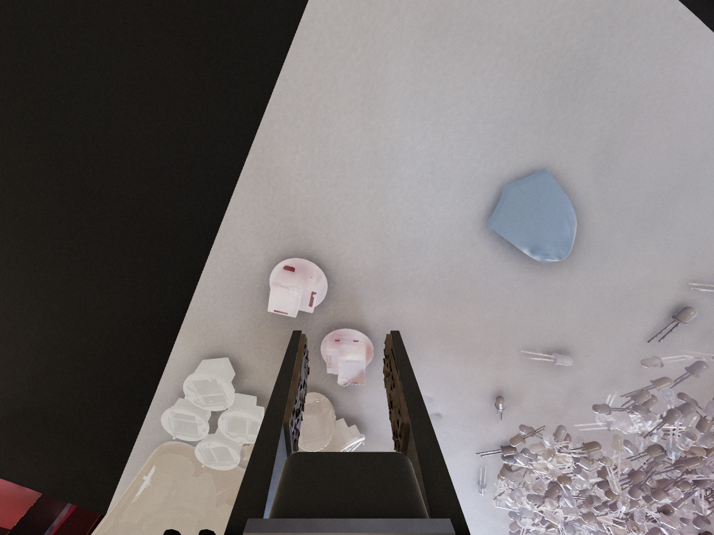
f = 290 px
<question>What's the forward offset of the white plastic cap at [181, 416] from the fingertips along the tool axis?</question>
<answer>0.015 m</answer>
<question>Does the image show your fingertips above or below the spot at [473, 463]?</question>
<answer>Above</answer>
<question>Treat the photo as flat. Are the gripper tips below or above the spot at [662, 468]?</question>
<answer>Above</answer>
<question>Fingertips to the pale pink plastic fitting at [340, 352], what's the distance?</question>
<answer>0.010 m</answer>
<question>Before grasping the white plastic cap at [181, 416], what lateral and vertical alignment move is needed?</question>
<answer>Left by 0.102 m, then down by 0.064 m</answer>
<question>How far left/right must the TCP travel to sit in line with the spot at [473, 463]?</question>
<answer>Right by 0.087 m</answer>
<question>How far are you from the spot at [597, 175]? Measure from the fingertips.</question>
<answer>0.133 m</answer>
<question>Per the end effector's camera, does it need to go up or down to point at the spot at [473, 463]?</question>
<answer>Down</answer>
